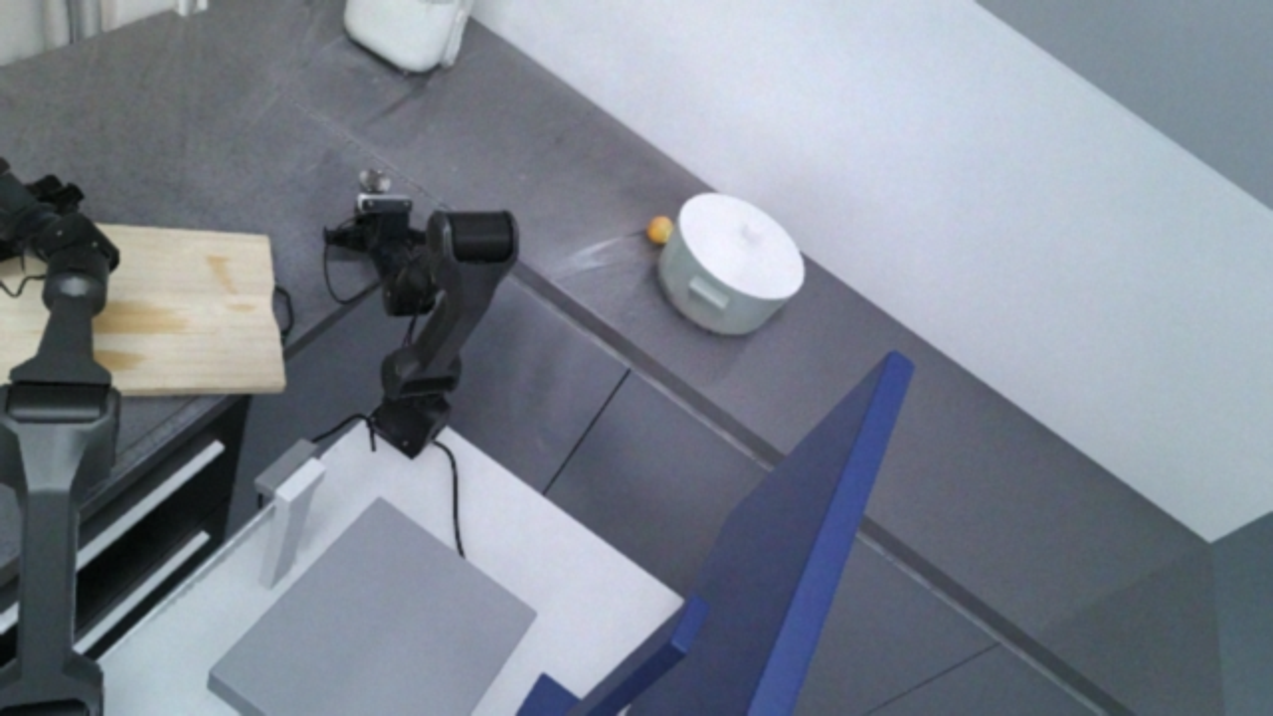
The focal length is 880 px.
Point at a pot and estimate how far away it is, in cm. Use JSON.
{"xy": [725, 305], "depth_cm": 150.4}
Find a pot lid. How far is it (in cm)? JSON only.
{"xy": [717, 225], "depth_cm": 156.8}
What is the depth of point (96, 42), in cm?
141.8
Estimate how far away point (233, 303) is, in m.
1.205
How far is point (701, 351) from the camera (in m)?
1.580
